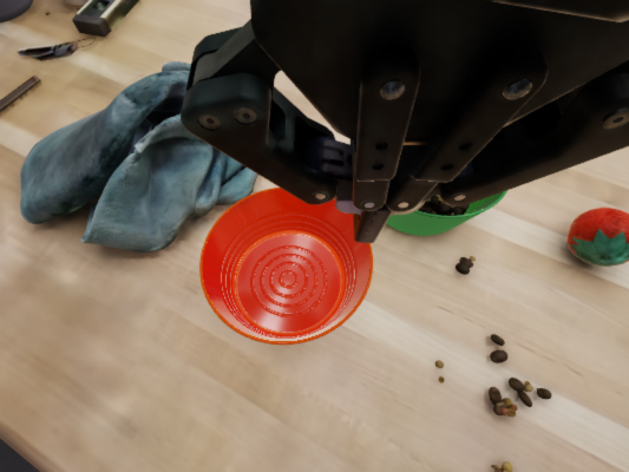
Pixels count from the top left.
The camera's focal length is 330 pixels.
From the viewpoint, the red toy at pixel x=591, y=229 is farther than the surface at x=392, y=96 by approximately 8 in.
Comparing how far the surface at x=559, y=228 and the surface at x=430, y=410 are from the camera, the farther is the surface at x=559, y=228.
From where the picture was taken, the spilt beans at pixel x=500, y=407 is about 9 in away.
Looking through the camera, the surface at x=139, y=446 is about 9 in away.
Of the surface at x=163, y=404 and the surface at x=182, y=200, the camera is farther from the surface at x=182, y=200.
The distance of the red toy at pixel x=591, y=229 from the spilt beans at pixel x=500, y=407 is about 6 in.
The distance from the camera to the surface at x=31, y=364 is 9 in.
